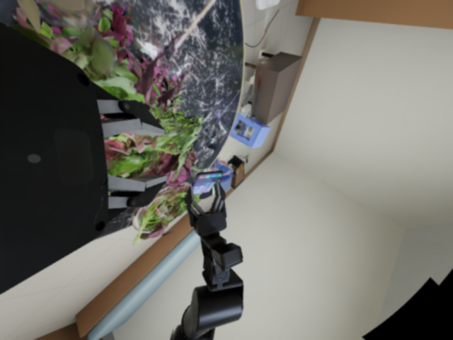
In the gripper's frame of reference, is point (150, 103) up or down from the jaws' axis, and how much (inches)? 3.7 in up
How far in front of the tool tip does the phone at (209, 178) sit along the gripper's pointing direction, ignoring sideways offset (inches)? approx. 6.8 in
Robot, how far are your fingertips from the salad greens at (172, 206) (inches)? approx. 15.9 in
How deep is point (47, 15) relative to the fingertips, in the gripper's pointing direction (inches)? approx. 0.8 in
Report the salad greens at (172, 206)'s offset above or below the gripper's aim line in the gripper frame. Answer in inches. 7.7 in down
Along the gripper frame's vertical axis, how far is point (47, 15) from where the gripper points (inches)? 6.8 in up
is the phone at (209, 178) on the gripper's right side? yes
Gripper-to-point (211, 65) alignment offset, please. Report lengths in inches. 1.0 in to the right and 9.4 in up
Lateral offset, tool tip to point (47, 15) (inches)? 5.6 in to the left
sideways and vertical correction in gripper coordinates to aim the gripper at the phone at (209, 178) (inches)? 1.1 in to the right and 2.3 in down
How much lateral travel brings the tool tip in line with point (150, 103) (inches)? 2.5 in to the left
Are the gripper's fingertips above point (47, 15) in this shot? no
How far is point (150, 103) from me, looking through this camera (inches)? approx. 9.6 in
